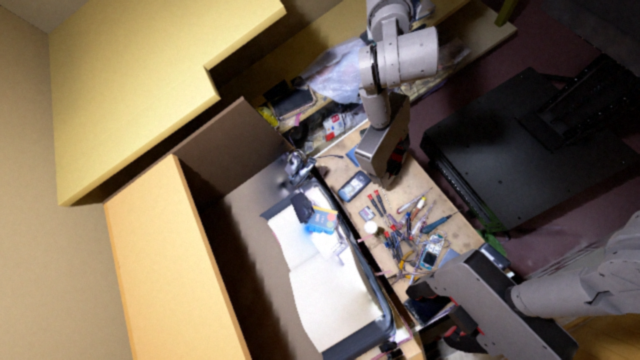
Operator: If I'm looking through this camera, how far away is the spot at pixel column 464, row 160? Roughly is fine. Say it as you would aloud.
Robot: Ninety-seven centimetres.
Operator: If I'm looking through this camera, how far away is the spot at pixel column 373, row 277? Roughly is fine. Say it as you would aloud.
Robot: Fifty-four centimetres.
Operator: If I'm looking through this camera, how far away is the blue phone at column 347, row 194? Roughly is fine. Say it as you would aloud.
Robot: Seventy-eight centimetres.
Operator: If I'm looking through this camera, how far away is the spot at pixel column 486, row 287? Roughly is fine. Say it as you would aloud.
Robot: Thirty-six centimetres.
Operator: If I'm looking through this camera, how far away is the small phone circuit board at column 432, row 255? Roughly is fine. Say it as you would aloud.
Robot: Sixty-six centimetres.
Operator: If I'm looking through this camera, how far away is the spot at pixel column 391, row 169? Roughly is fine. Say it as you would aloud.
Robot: Seventy-six centimetres.
